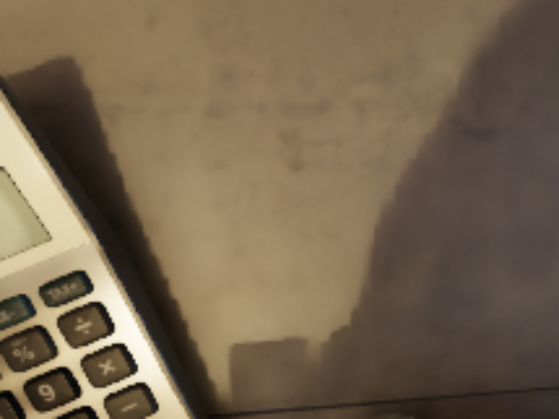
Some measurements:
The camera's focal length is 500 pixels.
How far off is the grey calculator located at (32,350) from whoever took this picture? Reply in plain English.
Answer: 16.2 cm from the camera.
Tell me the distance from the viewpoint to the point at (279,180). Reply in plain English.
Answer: That's 17.1 cm.
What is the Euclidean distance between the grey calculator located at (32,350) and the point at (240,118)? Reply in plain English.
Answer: That's roughly 9.3 cm.
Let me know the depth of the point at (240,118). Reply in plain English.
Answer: That's 17.2 cm.
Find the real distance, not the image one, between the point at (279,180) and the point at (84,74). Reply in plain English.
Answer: They're about 6.7 cm apart.
